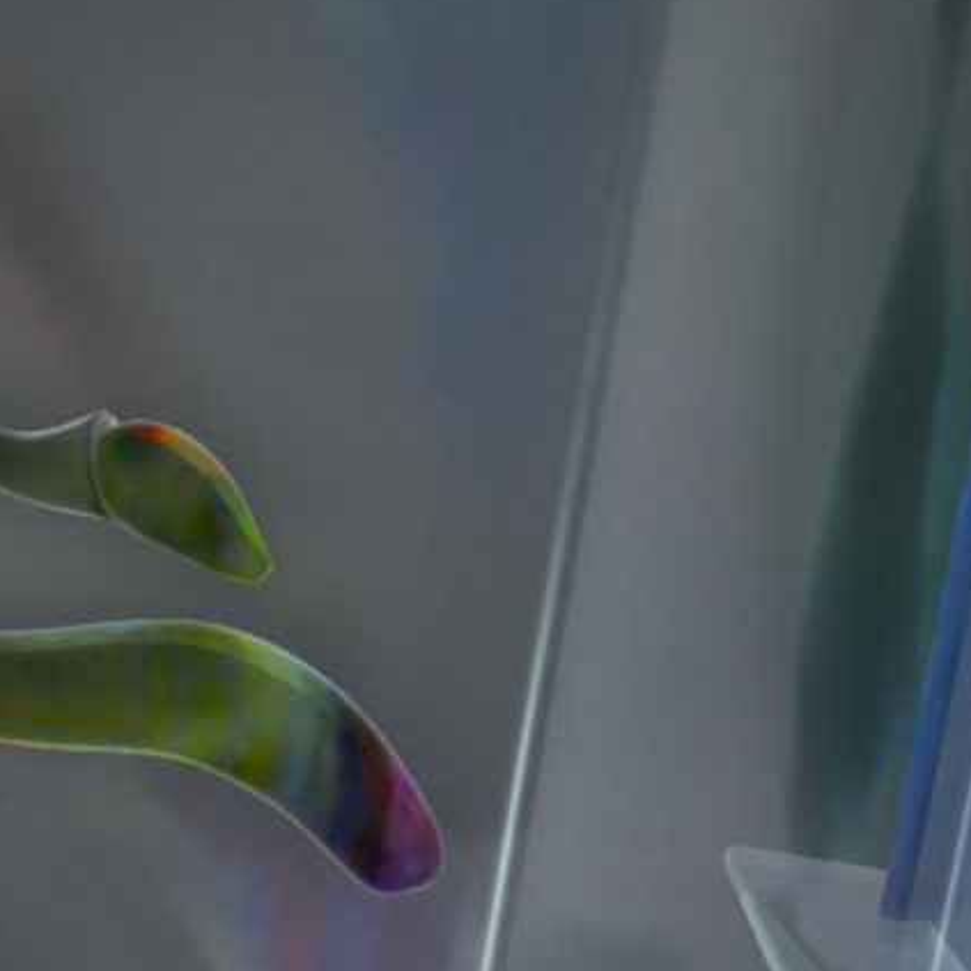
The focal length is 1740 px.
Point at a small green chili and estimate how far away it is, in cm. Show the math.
Position in the image: (141, 469)
Opposite edges: (53, 509), (89, 415)
Size in pixels = sqrt((89 - 53)**2 + (509 - 415)**2) = 101 px
Real size ~ 1.2 cm
Depth = focal length * real size / size in pixels = 1740 * 1.2 / 101 = 20.7 cm
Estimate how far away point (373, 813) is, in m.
0.211
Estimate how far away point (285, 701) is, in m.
0.209
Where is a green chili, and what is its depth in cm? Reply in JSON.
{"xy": [152, 664], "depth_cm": 20.9}
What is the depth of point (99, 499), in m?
0.210
